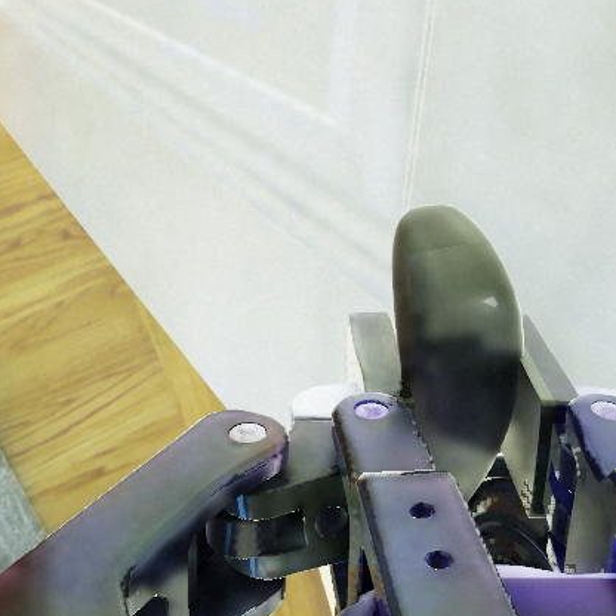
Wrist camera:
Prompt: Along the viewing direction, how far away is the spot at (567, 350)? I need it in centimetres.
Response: About 19.0 cm

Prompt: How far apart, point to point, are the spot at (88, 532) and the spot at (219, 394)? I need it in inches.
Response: About 11.2 in

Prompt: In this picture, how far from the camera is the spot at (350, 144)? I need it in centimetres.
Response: About 26.2 cm

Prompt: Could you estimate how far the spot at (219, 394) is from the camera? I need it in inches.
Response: About 15.0 in

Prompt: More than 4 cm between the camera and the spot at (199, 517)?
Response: Yes

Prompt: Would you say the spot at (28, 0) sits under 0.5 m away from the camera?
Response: No

